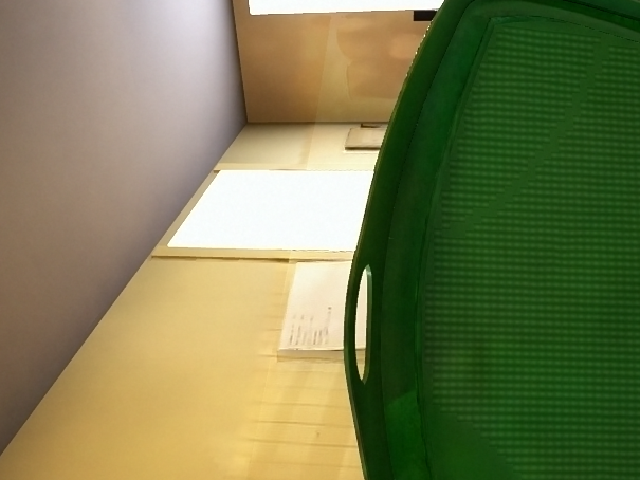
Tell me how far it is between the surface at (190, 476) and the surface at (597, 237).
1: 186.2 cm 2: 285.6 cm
1

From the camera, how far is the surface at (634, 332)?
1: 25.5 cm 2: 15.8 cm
1

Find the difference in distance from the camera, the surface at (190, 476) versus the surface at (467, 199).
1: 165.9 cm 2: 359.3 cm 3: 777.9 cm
1

